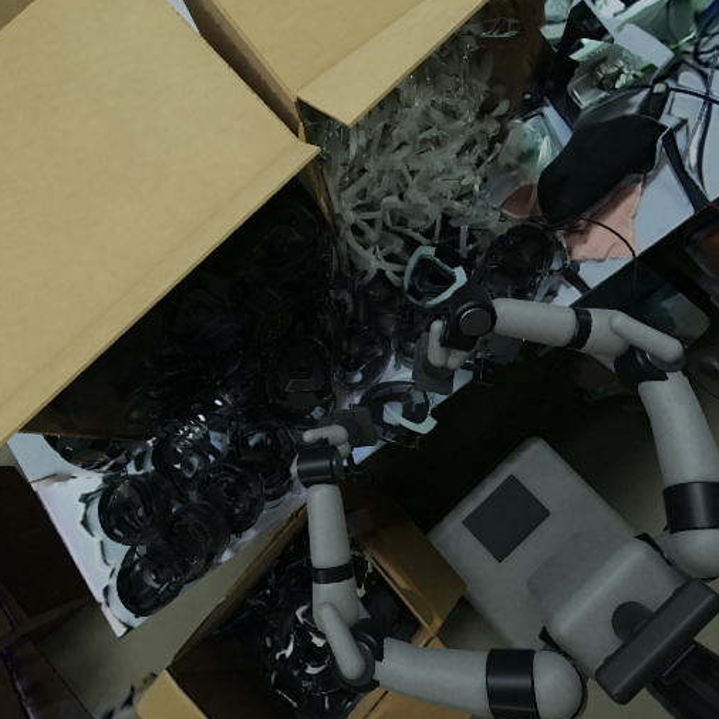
Q1. How much depth separates the surface at (624, 87) from the surface at (289, 657)?
a. 43.7 centimetres
b. 4.1 centimetres
c. 9.1 centimetres
d. 19.9 centimetres
A1. a. 43.7 centimetres

Q2. Depth reading at the surface at (68, 347)?
a. 120.5 centimetres
b. 33.0 centimetres
c. 50.8 centimetres
d. 78.3 centimetres
A2. d. 78.3 centimetres

Q3. How far apart, point to point, are the surface at (289, 657) and the surface at (7, 117)?
a. 313.4 centimetres
b. 686.4 centimetres
c. 143.1 centimetres
d. 65.3 centimetres
A3. c. 143.1 centimetres

Q4. Between the surface at (624, 87) and the surface at (114, 527), what's the distance?
a. 135.0 centimetres
b. 281.5 centimetres
A4. a. 135.0 centimetres

Q5. If I'm looking through this camera, how far away is the surface at (114, 527)?
a. 166.1 centimetres
b. 232.7 centimetres
c. 118.6 centimetres
A5. c. 118.6 centimetres

Q6. What's the depth to the surface at (7, 117)?
a. 86.0 centimetres
b. 183.7 centimetres
A6. a. 86.0 centimetres

Q7. Where along the depth axis is the surface at (260, 357), counting from the camera?
a. 25.3 centimetres
b. 112.3 centimetres
c. 53.3 centimetres
A7. b. 112.3 centimetres

Q8. Please report the distance between the lens and the surface at (544, 7).
a. 187.6 centimetres
b. 107.4 centimetres
A8. b. 107.4 centimetres

